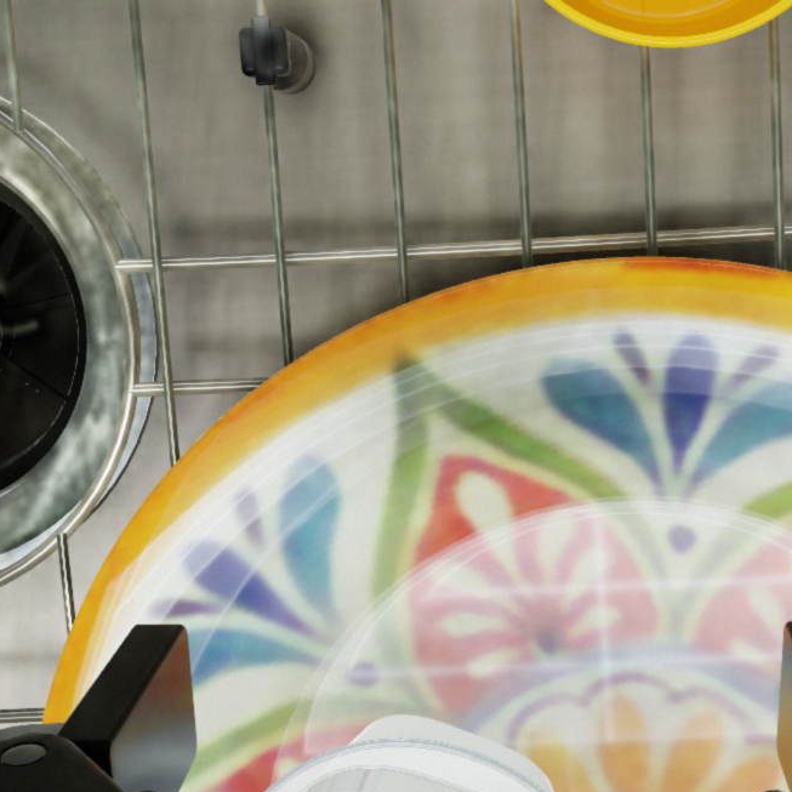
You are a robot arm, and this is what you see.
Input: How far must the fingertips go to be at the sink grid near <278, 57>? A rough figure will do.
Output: 0.15 m.
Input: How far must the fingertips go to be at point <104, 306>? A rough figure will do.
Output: 0.17 m.
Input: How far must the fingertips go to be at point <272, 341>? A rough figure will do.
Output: 0.14 m.
